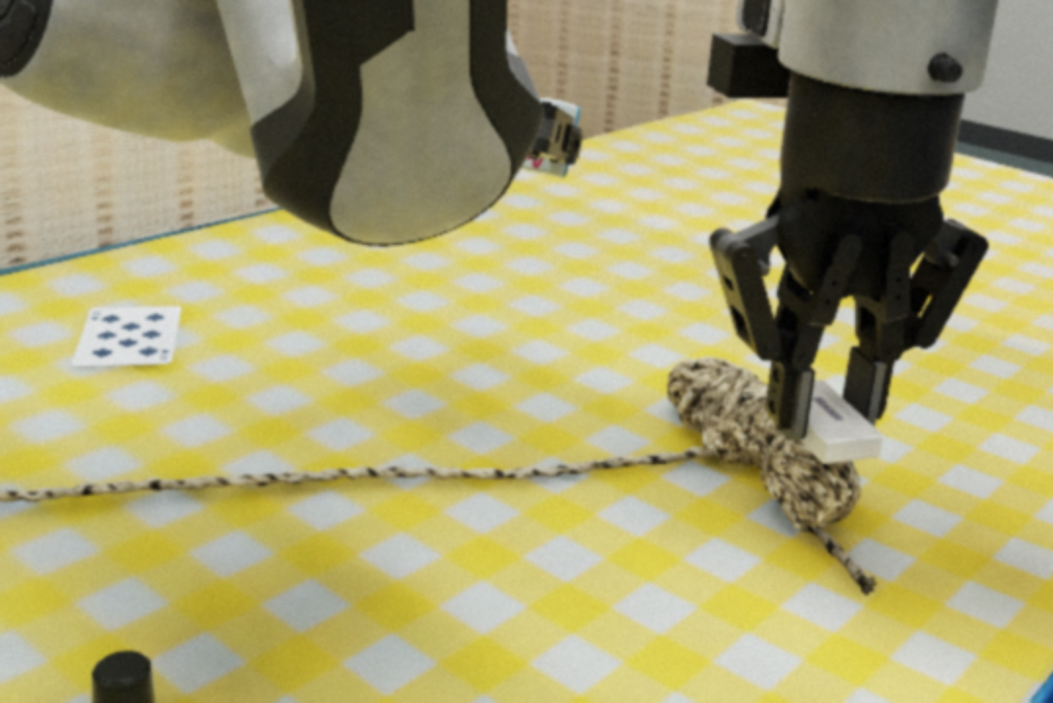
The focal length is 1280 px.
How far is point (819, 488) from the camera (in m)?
0.629
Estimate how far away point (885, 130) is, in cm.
52.4
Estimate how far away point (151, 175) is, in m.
1.020
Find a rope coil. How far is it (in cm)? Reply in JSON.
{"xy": [709, 380], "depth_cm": 73.1}
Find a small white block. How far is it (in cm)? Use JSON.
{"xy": [834, 437], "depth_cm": 58.1}
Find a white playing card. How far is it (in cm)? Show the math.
Pixel: (128, 339)
Edge pixels: (82, 336), (175, 336)
Apparent size = 175 - 82 = 93 px
True size ≈ 5.5 cm
Depth = focal length * true size / apparent size = 1280 * 5.5 / 93 = 75.7 cm
